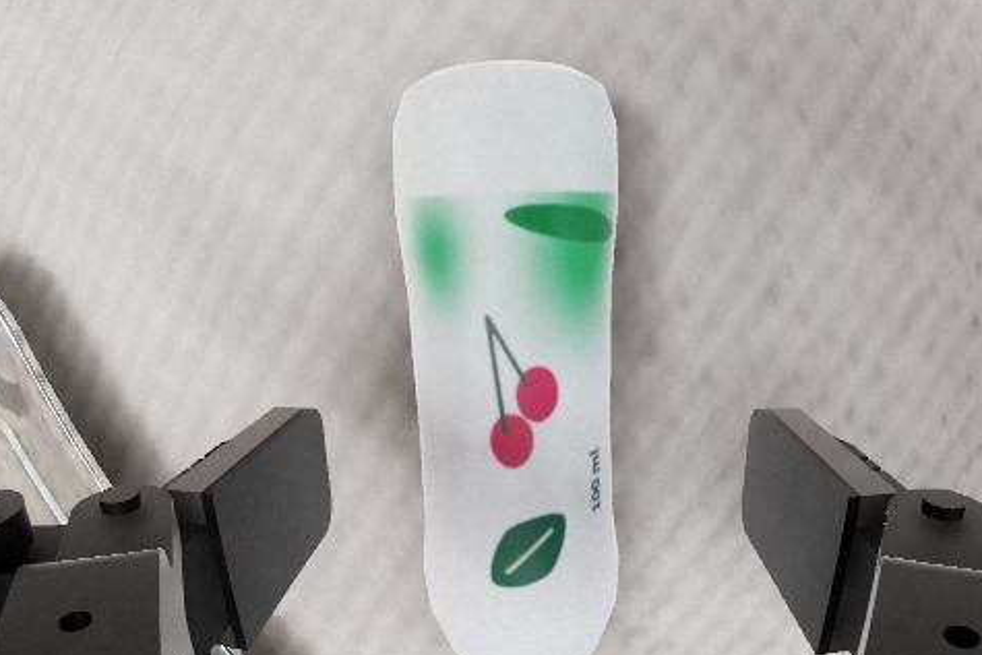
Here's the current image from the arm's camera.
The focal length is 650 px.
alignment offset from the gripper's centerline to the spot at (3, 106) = left 136mm / up 75mm
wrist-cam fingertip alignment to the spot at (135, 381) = left 94mm / up 6mm
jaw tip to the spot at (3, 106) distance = 158mm
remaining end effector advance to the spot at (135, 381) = 27mm
